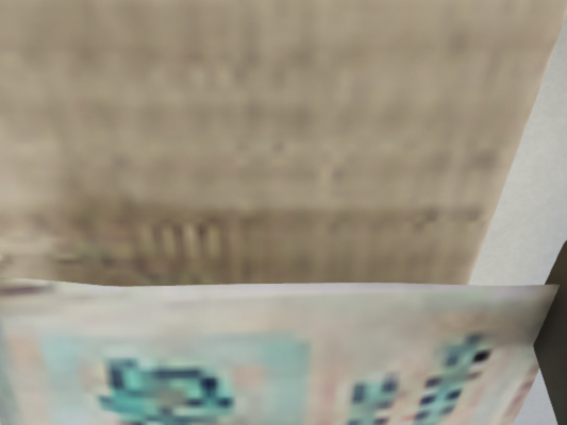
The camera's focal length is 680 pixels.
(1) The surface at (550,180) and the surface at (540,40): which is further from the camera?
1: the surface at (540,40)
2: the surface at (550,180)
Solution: 2
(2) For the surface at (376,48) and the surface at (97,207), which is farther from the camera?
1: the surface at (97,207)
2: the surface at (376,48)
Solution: 1
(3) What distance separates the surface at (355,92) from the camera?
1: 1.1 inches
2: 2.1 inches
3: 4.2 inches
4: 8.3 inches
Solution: 3
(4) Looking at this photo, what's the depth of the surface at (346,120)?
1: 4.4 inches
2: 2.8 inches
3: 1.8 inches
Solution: 1
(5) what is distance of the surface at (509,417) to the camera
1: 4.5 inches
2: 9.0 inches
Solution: 1
